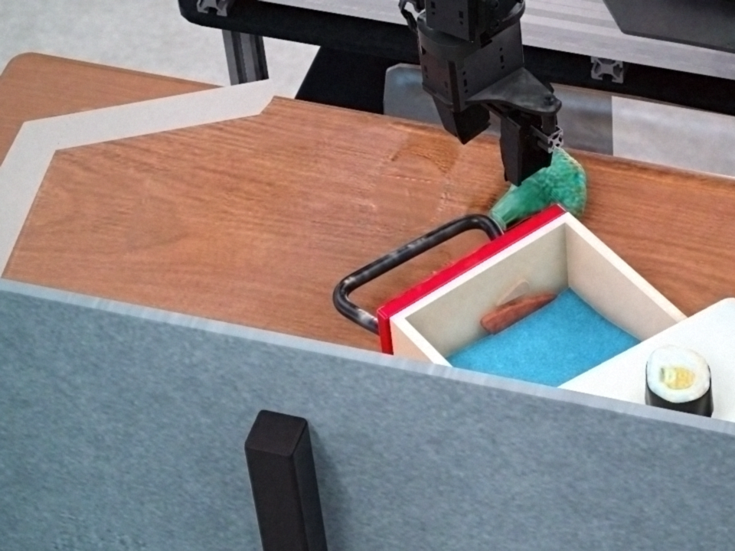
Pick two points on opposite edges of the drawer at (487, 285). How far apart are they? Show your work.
Real span ≈ 15.8 cm
Opposite edges: (334, 306), (631, 267)
Span in pixels = sqrt((631 - 334)^2 + (306 - 267)^2) = 300 px
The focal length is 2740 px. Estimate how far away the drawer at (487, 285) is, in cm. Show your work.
Depth = focal length * real span / span in pixels = 2740 * 15.8 / 300 = 144.3 cm
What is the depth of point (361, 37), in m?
1.653
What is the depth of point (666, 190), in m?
1.498
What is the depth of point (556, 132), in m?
1.383
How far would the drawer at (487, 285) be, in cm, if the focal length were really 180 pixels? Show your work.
Depth = focal length * real span / span in pixels = 180 * 15.8 / 300 = 9.5 cm
